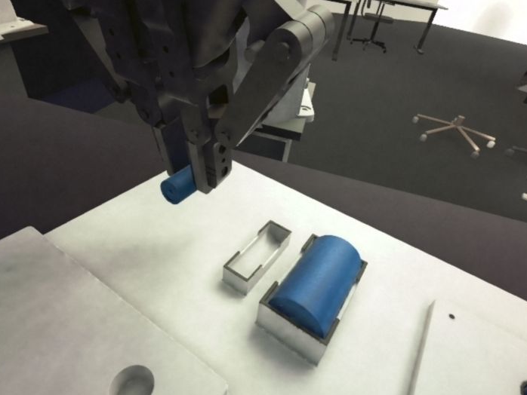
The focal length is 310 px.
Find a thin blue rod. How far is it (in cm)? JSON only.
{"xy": [185, 182], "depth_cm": 16.8}
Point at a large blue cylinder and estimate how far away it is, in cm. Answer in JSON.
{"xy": [308, 288], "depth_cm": 15.5}
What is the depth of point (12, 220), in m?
0.21
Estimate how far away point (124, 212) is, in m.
0.23
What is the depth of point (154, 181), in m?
0.26
